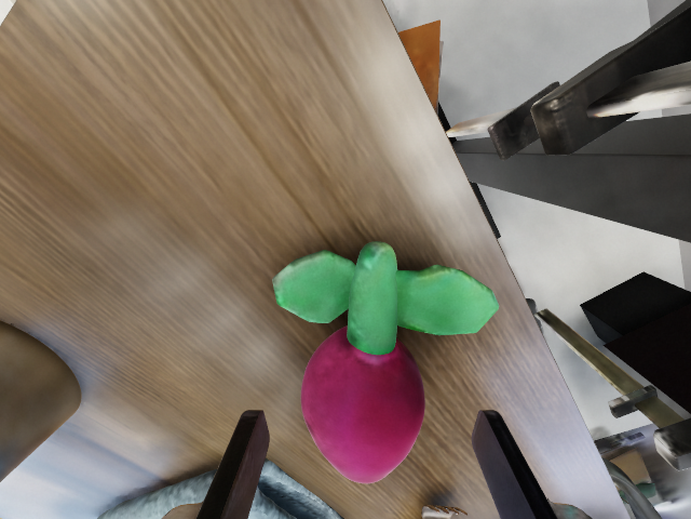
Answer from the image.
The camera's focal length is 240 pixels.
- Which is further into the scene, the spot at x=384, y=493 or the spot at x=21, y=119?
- Comparing the spot at x=21, y=119 and the spot at x=384, y=493, the more distant object is the spot at x=384, y=493.
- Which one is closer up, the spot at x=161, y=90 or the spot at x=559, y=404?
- Checking the spot at x=161, y=90 against the spot at x=559, y=404, the one with less depth is the spot at x=161, y=90.
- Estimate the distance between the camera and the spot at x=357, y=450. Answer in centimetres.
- The depth of the spot at x=357, y=450 is 8.9 cm.
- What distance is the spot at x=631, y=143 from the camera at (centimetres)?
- In this image, the depth of the spot at x=631, y=143 is roughly 19.5 cm.
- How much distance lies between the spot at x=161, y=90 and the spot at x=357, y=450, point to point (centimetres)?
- The 3D distance between the spot at x=161, y=90 and the spot at x=357, y=450 comes to 14.4 cm.
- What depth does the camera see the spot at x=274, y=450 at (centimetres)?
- From the viewpoint of this photo, the spot at x=274, y=450 is 17.1 cm away.
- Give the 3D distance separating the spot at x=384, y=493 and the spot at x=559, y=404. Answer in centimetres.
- As the crow flies, the spot at x=384, y=493 to the spot at x=559, y=404 is 14.5 cm.
